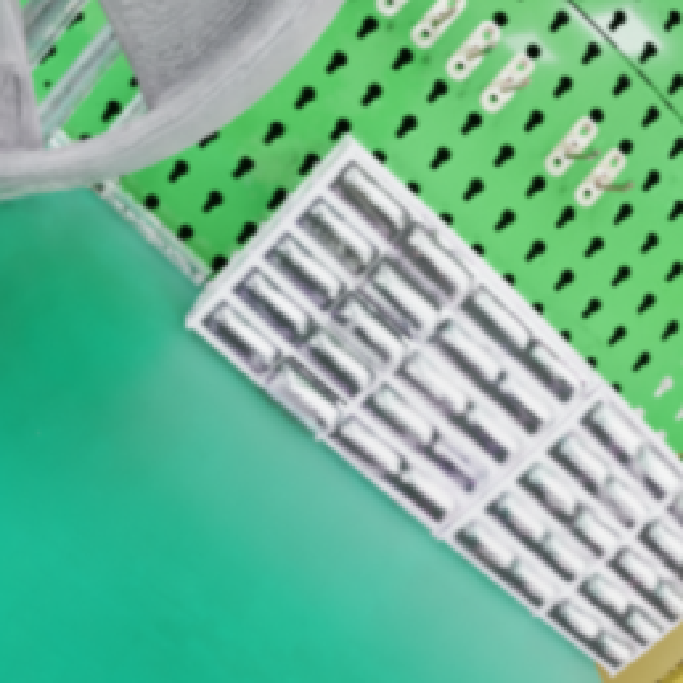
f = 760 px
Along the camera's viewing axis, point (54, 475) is 37.9 cm out.
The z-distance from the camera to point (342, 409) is 69.0 cm.
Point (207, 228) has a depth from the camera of 80.3 cm.
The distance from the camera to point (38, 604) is 30.3 cm.
